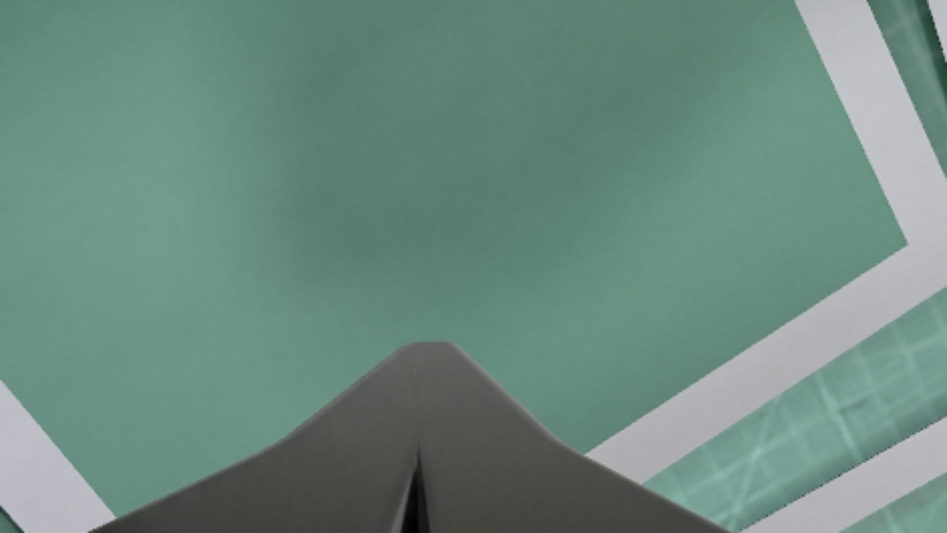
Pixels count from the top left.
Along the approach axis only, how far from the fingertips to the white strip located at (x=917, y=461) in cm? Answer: 18.6 cm
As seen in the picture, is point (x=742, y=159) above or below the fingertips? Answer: above
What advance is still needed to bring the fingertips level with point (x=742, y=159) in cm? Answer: 18.5 cm
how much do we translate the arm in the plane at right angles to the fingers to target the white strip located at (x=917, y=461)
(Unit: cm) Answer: right by 10.8 cm / down by 13.4 cm
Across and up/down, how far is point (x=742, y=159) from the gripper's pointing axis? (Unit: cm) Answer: right by 6.1 cm / down by 5.8 cm
